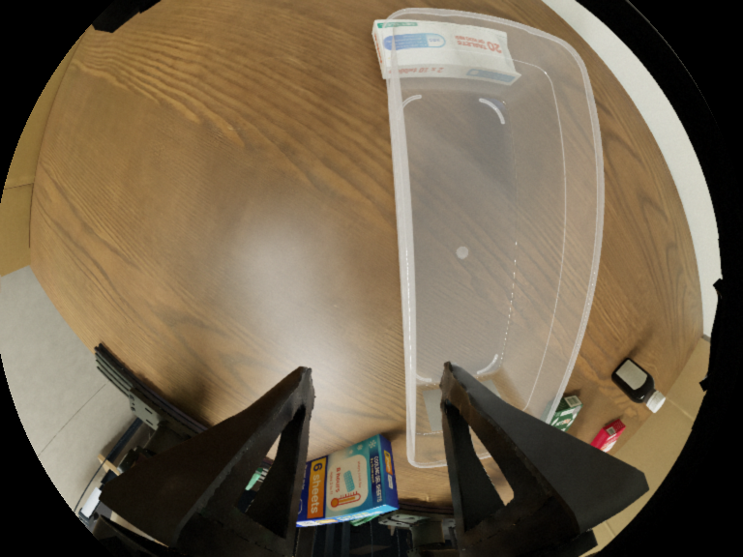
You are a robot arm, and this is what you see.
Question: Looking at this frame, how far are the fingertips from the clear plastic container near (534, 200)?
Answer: 18.9 cm

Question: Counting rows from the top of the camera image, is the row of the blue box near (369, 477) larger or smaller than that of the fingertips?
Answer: larger

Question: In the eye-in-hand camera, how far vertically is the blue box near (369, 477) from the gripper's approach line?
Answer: 23.8 cm down

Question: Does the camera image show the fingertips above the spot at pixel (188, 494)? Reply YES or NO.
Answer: YES

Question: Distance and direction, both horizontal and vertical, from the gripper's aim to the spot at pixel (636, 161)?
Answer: 34.0 cm to the right / 13.4 cm up

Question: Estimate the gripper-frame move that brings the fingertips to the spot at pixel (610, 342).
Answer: 35.8 cm to the right / 12.5 cm down / 13.1 cm forward

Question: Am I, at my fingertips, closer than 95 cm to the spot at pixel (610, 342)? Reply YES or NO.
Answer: YES

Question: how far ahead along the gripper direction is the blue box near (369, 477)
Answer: 5.3 cm

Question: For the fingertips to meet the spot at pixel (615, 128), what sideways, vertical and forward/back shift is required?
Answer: 29.2 cm to the right / 16.5 cm up / 16.5 cm forward

